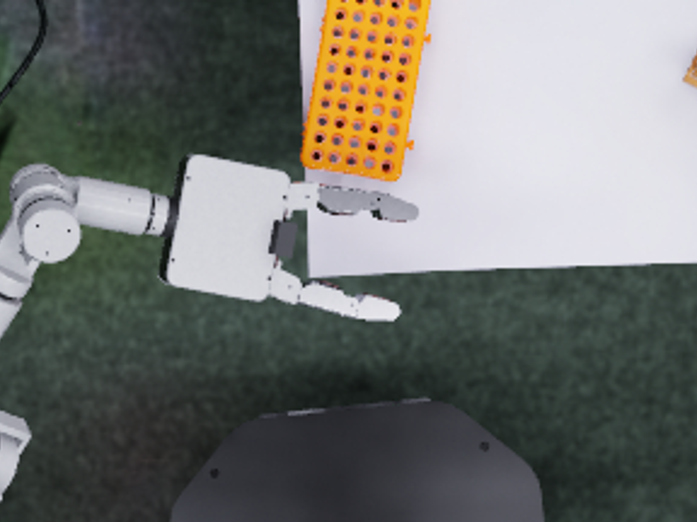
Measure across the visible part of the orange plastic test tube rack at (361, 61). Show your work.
Real size ≈ 12.6 cm
Edges: (314, 76), (415, 92)
Size in the image = √((415 − 314)² + (92 − 76)²) = 102 px
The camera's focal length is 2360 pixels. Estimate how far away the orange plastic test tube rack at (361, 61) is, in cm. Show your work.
Distance = focal length × real size / size in the image = 2360 × 12.6 / 102 = 291.5 cm
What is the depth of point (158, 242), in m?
3.591
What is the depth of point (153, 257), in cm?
359.2
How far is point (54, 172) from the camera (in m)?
2.678
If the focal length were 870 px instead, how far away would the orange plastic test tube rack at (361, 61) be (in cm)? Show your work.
Distance = focal length × real size / size in the image = 870 × 12.6 / 102 = 107.5 cm
